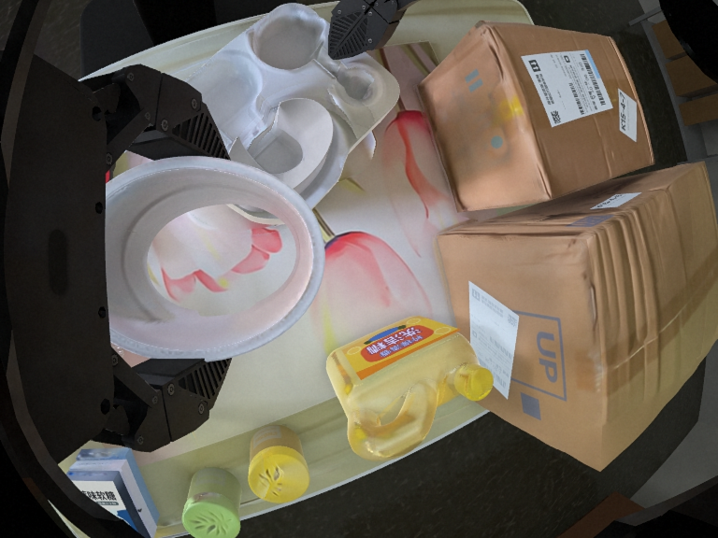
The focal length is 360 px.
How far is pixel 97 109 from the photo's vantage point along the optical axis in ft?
0.212

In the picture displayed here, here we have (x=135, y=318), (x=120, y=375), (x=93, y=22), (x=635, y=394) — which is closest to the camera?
(x=120, y=375)

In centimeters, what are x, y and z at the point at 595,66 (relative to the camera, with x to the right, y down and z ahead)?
(27.0, -23.2, 31.1)

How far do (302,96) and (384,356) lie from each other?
269 millimetres

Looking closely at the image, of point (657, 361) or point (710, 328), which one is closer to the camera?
point (657, 361)

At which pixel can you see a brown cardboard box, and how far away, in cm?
(529, 118), 28.3 cm

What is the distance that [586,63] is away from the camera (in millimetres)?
306

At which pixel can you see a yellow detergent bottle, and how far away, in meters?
(390, 387), 0.297 meters

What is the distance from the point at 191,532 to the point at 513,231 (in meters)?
0.462

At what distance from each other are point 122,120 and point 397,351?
28.5cm

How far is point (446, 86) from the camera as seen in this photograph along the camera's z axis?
0.360 metres

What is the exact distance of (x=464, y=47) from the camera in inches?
11.99

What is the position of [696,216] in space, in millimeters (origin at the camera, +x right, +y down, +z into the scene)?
(377, -59, 280)

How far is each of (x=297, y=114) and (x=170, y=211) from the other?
15.3 centimetres

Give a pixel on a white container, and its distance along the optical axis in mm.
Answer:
(176, 186), 181 mm

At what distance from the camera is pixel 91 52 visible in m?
0.610

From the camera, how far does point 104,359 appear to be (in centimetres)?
6.9

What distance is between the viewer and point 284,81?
0.335m

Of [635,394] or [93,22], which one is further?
[93,22]

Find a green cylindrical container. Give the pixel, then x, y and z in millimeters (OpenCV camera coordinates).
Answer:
[199, 485], at (-179, 243, 332)

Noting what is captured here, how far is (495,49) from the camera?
272 millimetres
